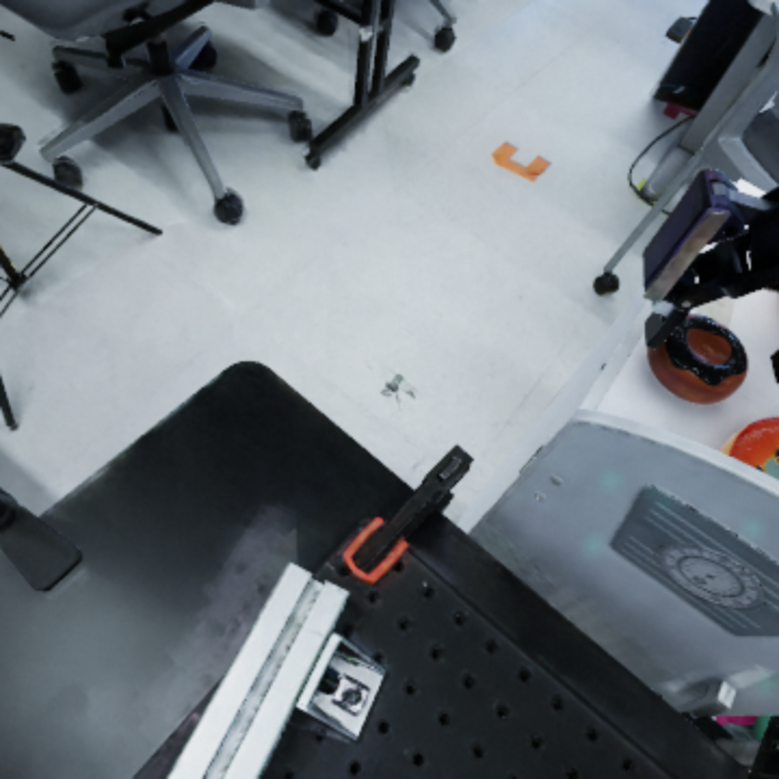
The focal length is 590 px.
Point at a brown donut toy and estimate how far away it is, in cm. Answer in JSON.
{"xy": [719, 360], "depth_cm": 36.0}
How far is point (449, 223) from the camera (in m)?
1.574
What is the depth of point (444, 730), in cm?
34.4
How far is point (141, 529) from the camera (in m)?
0.383
